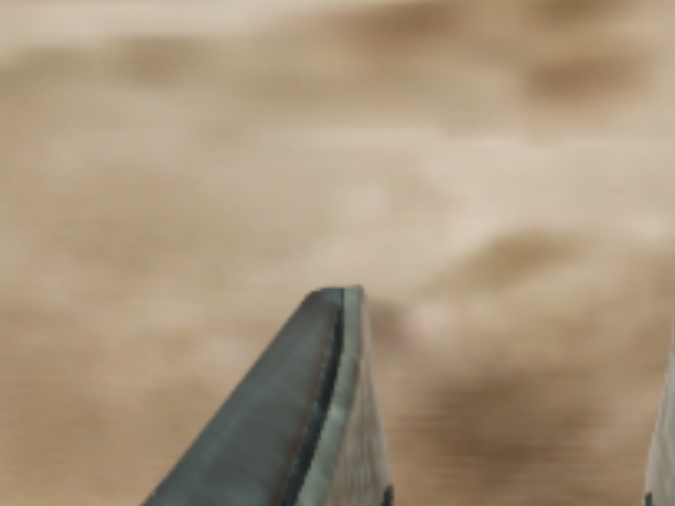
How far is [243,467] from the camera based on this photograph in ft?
0.275

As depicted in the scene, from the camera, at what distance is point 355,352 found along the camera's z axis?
0.316 ft

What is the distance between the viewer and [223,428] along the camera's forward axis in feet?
0.289

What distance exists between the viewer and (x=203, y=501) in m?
0.081

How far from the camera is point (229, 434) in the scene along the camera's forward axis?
8.7 cm

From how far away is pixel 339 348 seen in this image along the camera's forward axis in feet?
0.322

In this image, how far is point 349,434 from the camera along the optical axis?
0.289 feet
